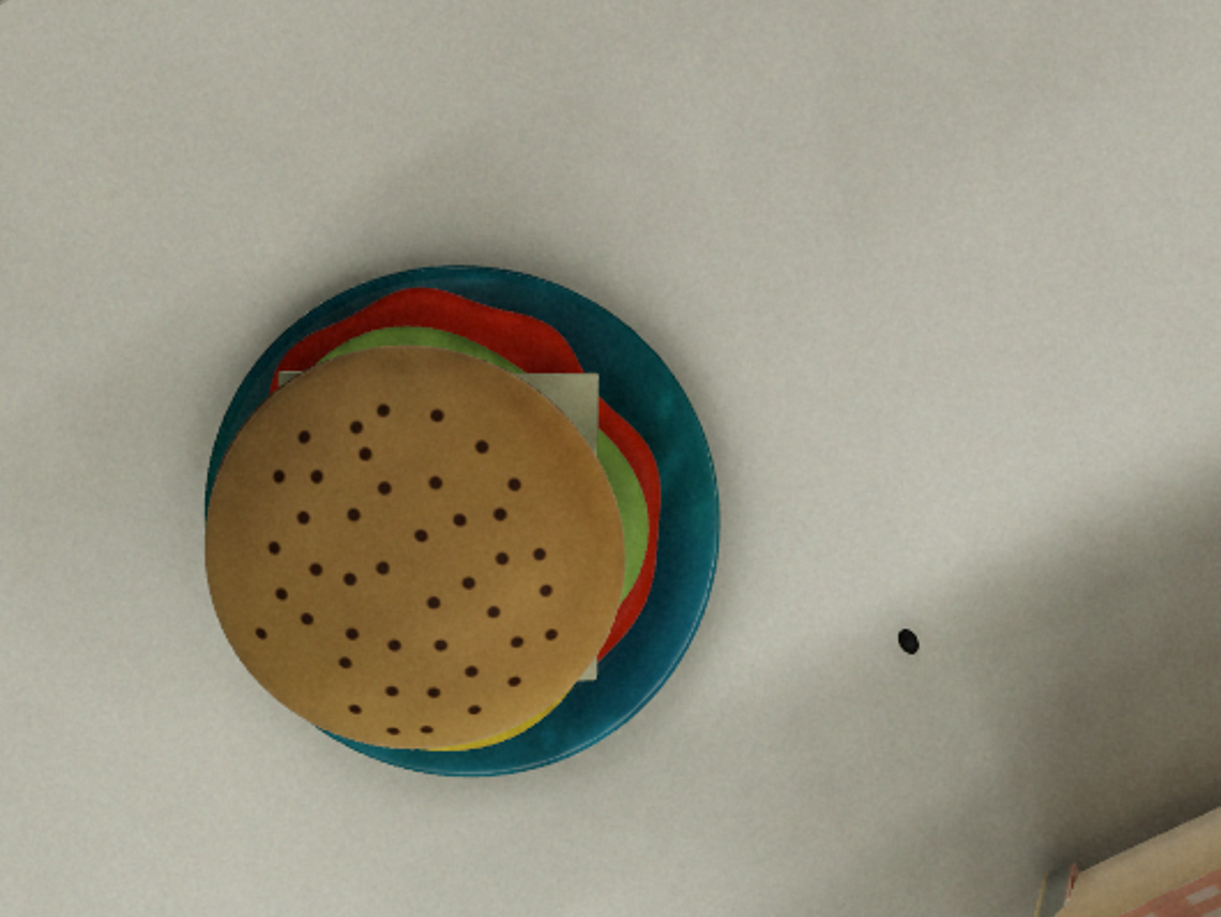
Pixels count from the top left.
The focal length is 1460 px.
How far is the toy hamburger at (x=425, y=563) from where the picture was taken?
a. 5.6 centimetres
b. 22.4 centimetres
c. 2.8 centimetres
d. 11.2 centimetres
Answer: b.
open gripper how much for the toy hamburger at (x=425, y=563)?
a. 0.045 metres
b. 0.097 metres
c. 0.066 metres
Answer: c.
